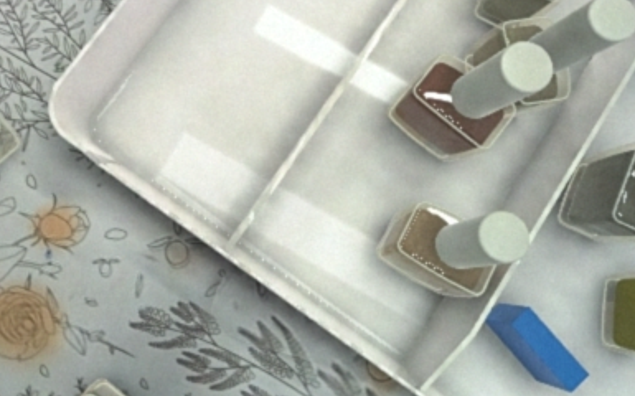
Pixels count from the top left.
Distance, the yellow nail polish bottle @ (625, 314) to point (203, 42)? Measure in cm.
About 18.7 cm.
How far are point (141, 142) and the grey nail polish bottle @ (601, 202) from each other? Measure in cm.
Roughly 16.8 cm.
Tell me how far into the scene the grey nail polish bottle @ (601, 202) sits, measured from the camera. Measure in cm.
Close to 21.7 cm.
